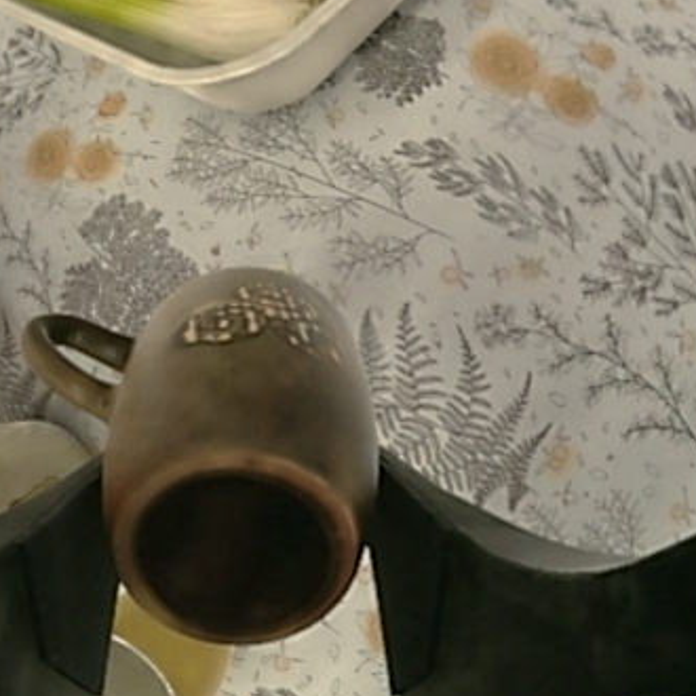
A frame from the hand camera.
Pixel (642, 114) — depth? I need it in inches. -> 10.9 inches
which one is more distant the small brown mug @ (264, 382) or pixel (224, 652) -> Pixel (224, 652)
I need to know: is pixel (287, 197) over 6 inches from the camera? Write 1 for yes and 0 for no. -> 1
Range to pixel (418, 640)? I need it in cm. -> 9.7 centimeters
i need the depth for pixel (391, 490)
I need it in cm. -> 11.9 centimeters
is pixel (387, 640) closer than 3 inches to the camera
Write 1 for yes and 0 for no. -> 0
